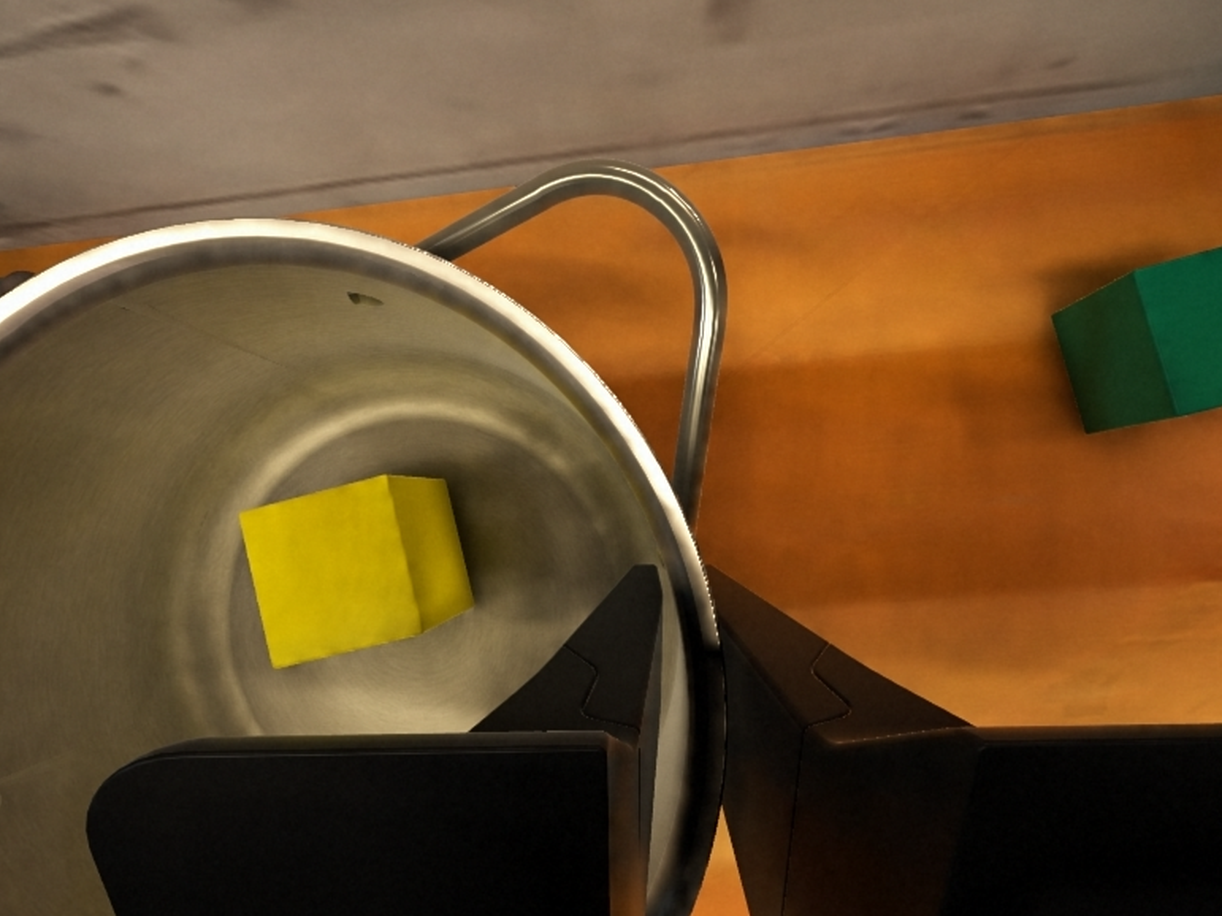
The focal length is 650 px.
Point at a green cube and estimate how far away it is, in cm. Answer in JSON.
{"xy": [1141, 333], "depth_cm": 12.5}
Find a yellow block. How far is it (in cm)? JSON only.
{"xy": [412, 569], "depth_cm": 11.5}
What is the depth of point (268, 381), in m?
0.135
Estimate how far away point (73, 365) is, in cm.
10.1
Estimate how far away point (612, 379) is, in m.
0.162
